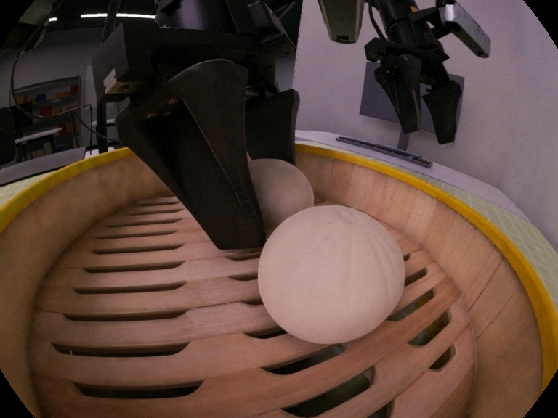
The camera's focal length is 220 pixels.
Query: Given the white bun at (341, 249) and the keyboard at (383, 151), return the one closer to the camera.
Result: white bun
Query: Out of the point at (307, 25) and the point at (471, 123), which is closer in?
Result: point at (471, 123)
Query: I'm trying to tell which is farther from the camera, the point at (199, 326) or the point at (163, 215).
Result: point at (163, 215)
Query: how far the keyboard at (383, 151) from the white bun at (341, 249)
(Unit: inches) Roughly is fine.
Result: 34
